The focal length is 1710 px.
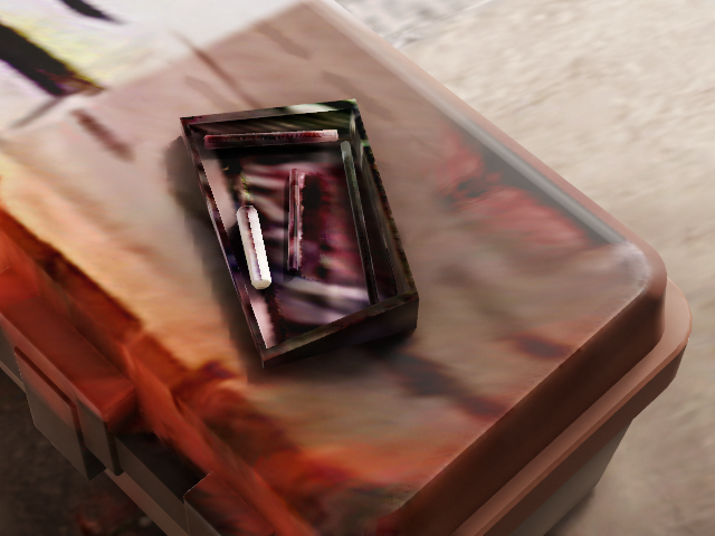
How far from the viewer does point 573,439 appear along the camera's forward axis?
764 millimetres

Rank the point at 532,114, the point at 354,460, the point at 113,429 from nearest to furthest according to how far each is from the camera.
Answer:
the point at 354,460 < the point at 113,429 < the point at 532,114

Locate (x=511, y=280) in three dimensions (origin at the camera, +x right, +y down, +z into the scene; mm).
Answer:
(68, 6, 753)

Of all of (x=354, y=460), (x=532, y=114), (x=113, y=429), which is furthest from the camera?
(x=532, y=114)

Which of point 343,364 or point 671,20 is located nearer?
point 343,364

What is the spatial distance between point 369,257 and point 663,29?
434mm

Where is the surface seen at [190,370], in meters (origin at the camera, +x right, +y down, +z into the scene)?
(-0.071, 0.043, 0.726)

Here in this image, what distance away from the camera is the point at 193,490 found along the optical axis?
728 mm

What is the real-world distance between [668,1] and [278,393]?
1.708 feet

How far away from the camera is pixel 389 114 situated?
31.69 inches

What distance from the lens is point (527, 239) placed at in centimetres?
76.6

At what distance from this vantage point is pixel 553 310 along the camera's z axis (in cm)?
74.5

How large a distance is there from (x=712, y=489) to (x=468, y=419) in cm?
25.9

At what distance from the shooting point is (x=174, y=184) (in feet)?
2.556

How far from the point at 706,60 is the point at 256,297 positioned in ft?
1.526

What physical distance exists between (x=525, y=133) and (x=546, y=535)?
272 mm

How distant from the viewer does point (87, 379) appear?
0.751 m

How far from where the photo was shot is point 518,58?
1.091 meters

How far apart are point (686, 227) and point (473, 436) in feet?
1.166

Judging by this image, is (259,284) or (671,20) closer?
(259,284)

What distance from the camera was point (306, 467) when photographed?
0.700 meters

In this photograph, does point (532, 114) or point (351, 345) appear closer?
point (351, 345)

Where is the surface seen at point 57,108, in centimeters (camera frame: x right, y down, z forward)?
(-14.1, -7.5, 80.3)
